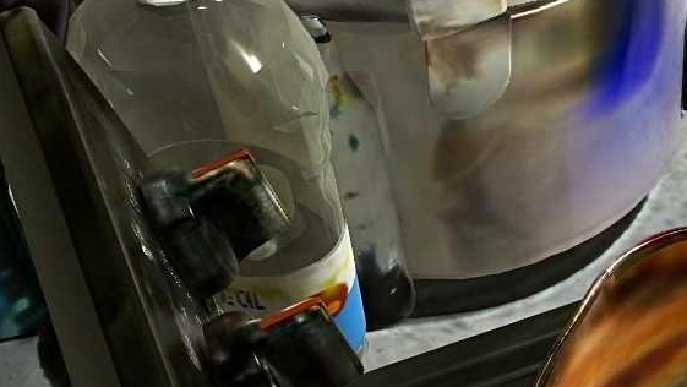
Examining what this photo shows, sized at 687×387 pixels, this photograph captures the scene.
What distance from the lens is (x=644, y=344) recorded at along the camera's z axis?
27.67 inches

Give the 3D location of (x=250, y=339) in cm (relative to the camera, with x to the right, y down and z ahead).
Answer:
(-2.9, 4.6, 53.8)

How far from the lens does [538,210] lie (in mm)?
859

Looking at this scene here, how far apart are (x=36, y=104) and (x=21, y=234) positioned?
329 mm

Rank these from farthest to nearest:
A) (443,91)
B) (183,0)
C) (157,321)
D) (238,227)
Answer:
(443,91)
(183,0)
(238,227)
(157,321)

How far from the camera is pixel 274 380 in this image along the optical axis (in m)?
0.537

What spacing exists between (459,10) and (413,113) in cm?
7.2

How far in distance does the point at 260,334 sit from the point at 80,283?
59mm

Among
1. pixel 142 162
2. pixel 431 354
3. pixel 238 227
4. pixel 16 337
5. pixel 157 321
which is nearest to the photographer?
pixel 157 321

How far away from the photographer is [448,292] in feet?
3.026

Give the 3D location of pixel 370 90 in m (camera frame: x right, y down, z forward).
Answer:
(0.012, -0.048, 0.792)

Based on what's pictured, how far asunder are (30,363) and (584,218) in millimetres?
306

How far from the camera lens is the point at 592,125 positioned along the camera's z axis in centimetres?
83.0

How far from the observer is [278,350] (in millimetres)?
543

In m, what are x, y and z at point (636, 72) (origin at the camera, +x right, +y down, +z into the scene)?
(0.141, -0.058, 0.827)

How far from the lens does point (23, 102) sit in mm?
572

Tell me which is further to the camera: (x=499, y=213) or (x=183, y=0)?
(x=499, y=213)

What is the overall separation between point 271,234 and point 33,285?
0.328 metres

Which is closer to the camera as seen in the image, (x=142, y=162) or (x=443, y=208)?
(x=142, y=162)

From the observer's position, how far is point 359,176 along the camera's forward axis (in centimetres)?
82.1

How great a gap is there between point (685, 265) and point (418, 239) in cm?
21.1

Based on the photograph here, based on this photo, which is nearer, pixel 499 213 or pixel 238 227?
pixel 238 227

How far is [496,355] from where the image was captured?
821 millimetres
